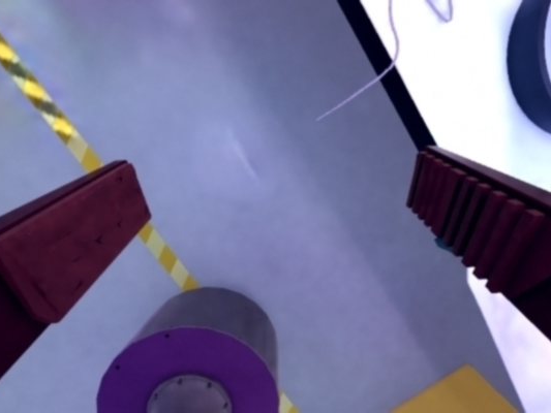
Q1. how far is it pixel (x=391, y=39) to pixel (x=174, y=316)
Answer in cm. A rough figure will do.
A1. 88 centimetres

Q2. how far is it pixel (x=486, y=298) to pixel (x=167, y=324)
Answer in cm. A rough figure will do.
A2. 79 centimetres

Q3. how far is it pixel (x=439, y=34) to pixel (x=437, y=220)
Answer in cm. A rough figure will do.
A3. 26 centimetres

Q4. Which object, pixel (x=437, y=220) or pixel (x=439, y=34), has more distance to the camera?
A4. pixel (x=439, y=34)

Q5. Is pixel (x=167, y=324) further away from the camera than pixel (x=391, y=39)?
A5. yes

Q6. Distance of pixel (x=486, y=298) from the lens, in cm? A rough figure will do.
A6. 26 centimetres

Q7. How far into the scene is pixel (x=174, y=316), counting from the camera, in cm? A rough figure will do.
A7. 78 centimetres

